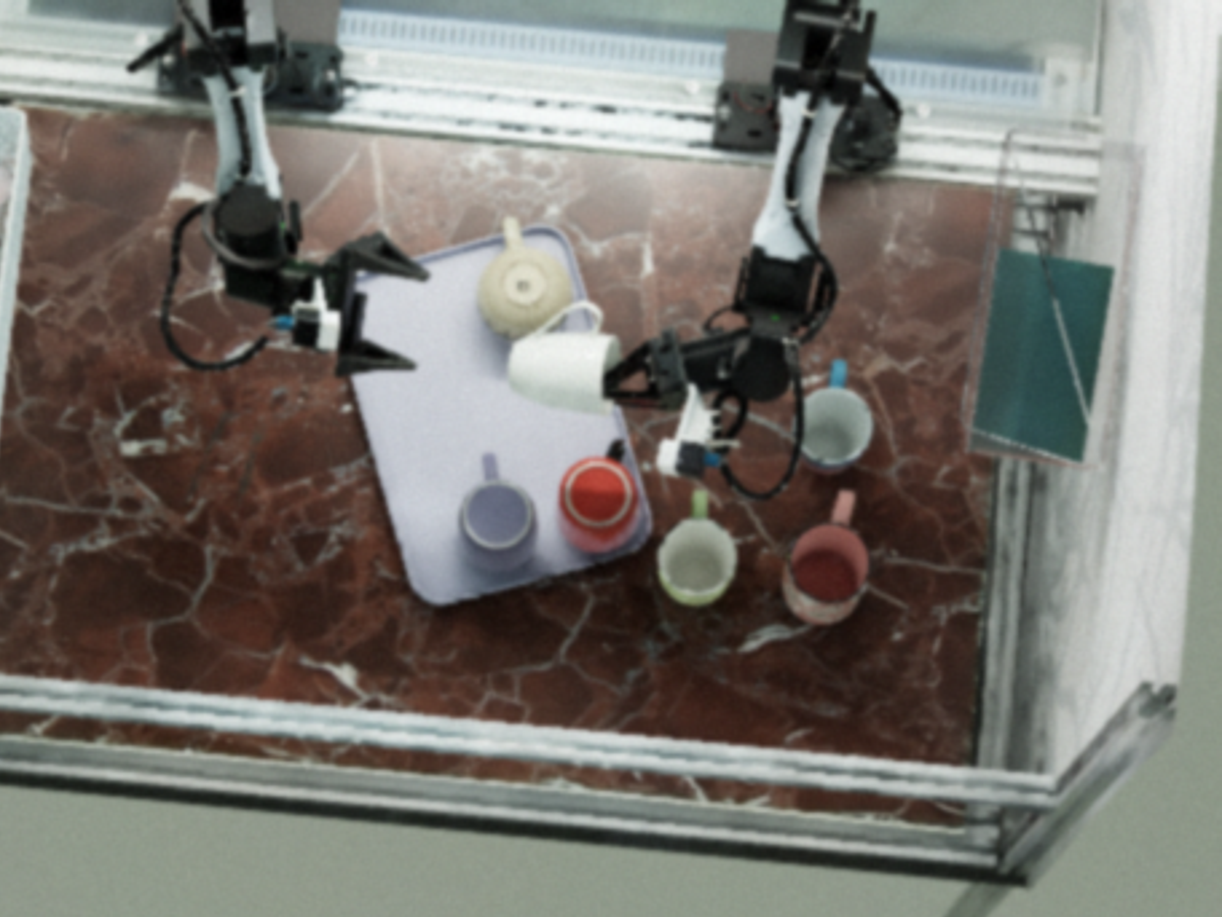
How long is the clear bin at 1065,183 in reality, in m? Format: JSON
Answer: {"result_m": 0.34}
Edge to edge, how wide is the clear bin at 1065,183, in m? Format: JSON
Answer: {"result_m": 0.14}
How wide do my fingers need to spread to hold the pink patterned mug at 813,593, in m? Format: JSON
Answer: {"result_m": 0.11}
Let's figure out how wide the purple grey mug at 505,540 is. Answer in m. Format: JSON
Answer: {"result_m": 0.08}
